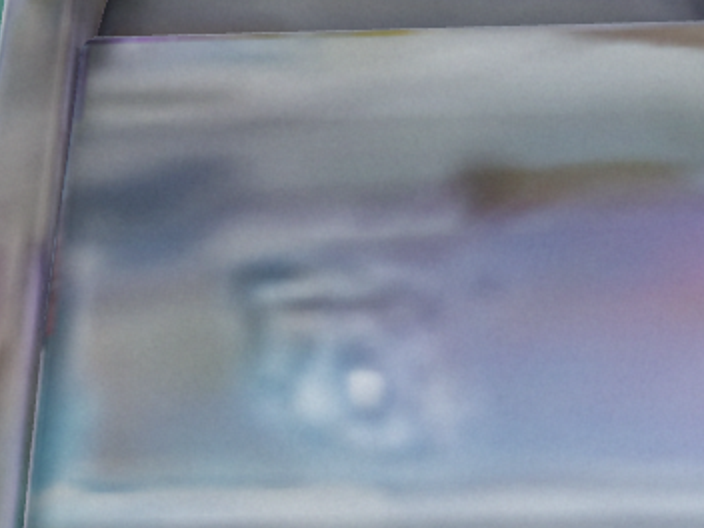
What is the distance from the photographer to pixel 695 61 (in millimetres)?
76

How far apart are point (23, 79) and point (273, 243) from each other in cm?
1.4

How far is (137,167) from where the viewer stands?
0.074 metres

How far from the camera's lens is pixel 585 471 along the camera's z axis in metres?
0.066

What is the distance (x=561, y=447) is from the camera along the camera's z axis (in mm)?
66

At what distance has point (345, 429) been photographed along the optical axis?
6.7 centimetres

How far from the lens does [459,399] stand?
68 millimetres

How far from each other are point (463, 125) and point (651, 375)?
15 millimetres

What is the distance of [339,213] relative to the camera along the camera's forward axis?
7.3cm

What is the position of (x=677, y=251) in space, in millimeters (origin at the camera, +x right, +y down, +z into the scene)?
(14, -1, 71)

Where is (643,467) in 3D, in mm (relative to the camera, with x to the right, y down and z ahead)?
(11, 8, 66)

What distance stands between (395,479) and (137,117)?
0.021 meters

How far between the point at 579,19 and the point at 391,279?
0.023m

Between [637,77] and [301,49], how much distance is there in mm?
15

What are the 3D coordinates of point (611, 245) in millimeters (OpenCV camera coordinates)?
(11, -1, 71)

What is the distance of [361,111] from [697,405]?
0.020 meters

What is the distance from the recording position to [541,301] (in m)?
0.070

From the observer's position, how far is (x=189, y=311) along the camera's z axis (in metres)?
0.070
